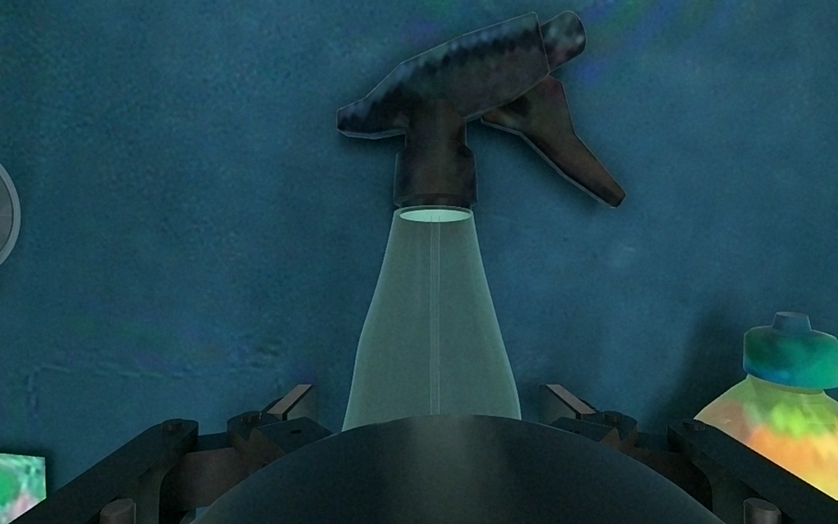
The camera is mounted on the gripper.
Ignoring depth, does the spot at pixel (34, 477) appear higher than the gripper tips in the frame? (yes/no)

No.

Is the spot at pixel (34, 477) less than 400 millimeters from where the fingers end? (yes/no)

Yes.

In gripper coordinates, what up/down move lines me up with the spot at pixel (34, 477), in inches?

1.3 inches down.

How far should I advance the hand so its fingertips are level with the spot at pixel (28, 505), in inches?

Roughly 0.6 inches.

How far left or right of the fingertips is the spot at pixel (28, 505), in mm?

173 millimeters to the left.

